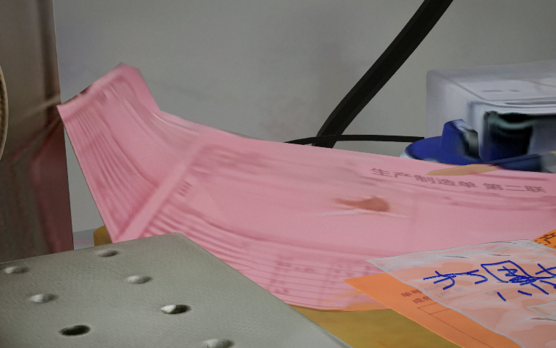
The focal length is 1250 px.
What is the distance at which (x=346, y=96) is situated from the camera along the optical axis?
27.45 inches

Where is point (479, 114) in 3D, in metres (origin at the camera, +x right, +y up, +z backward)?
(0.090, 0.027, -0.557)

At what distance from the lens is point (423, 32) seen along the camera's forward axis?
0.65 m

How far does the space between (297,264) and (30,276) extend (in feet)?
0.36

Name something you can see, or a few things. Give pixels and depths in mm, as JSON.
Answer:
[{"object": "clear bag", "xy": [443, 275], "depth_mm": 361}]

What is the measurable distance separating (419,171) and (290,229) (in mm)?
95

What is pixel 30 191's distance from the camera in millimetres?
422

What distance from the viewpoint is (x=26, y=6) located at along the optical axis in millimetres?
408

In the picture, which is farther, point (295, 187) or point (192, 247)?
point (295, 187)

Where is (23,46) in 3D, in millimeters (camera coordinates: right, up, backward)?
(-84, 42, -411)

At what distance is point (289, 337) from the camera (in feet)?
0.91

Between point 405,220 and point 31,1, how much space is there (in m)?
0.15

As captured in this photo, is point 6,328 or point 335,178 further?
point 335,178

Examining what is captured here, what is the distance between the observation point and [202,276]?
0.32m

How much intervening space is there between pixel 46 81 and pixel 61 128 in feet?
0.06

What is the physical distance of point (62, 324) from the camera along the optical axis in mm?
289

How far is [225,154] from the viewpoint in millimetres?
493

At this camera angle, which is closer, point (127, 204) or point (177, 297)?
point (177, 297)
